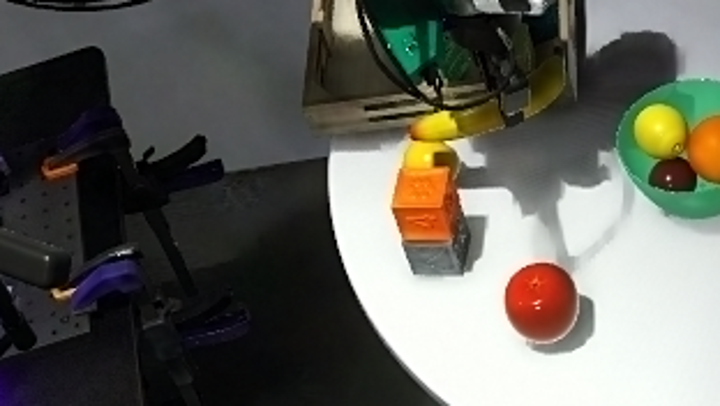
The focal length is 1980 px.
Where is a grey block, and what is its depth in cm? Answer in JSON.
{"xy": [414, 250], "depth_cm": 204.2}
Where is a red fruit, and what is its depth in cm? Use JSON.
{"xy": [531, 305], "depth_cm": 191.2}
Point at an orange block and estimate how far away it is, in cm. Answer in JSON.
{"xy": [416, 211], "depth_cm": 200.3}
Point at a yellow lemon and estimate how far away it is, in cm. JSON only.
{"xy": [656, 137], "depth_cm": 199.7}
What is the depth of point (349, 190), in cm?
218.1
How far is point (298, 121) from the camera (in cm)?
319.0
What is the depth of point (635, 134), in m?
2.023
